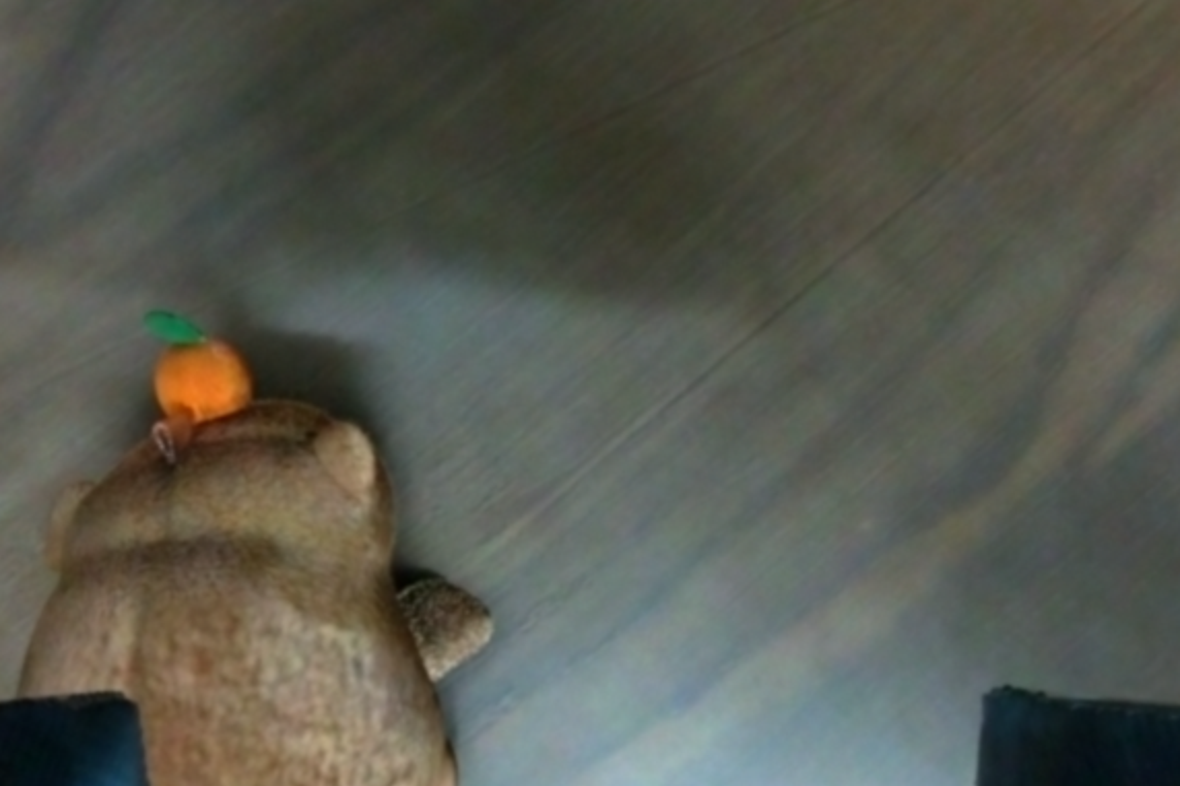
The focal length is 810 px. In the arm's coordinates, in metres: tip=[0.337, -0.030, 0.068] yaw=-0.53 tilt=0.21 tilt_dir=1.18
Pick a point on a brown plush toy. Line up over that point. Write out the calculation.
Brown plush toy: pixel (244, 679)
Spot straight below the gripper: (600, 609)
Error right in the picture ~ -0.059 m
Error up in the picture ~ -0.003 m
Picture right, in the arm's axes = (cos(yaw), sin(yaw)) = (cos(-0.53), sin(-0.53)) = (0.863, -0.506)
Picture up, in the arm's axes = (-sin(yaw), cos(yaw)) = (0.506, 0.863)
Move = error right * picture right + error up * picture up = -0.059 * (0.863, -0.506) + (-0.003) * (0.506, 0.863) = (-0.052, 0.027) m
New position = tip + move = (0.337, -0.030) + (-0.052, 0.027) = (0.285, -0.003) m
Distance to move = sqrt((-0.052)**2 + 0.027**2) = 0.059 m
Lined up before moving (within 0.02 m)? 0.059 >= 0.02, so no
